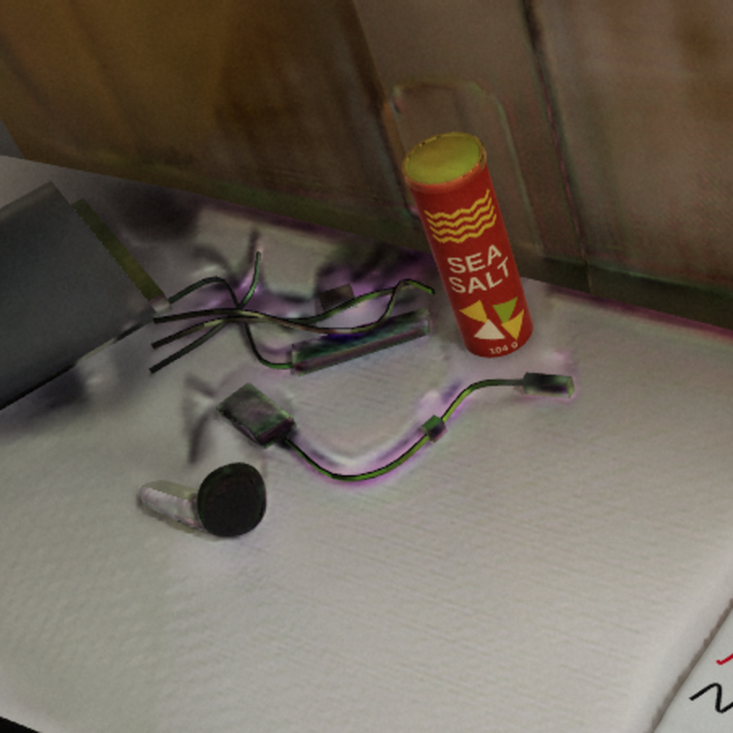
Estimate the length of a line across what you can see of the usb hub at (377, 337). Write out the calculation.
Real span ≈ 13.7 cm
Edges: (291, 361), (429, 323)
Span in pixels = sqrt((429 - 291)^2 + (361 - 323)^2) = 143 px
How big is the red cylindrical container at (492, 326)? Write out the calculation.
Real span ≈ 21.5 cm
Edges: (434, 134), (507, 353)
Span in pixels = sqrt((507 - 434)^2 + (353 - 134)^2) = 231 px
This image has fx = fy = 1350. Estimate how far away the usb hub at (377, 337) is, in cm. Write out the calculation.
Depth = focal length * real span / span in pixels = 1350 * 13.7 / 143 = 129.3 cm
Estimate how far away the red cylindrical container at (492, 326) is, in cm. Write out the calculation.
Depth = focal length * real span / span in pixels = 1350 * 21.5 / 231 = 125.6 cm
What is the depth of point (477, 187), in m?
1.14
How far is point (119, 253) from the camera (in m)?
1.47
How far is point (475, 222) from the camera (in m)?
1.16
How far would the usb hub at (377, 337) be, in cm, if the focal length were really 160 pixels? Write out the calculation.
Depth = focal length * real span / span in pixels = 160 * 13.7 / 143 = 15.3 cm
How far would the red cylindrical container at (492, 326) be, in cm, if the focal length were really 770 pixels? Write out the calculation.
Depth = focal length * real span / span in pixels = 770 * 21.5 / 231 = 71.7 cm
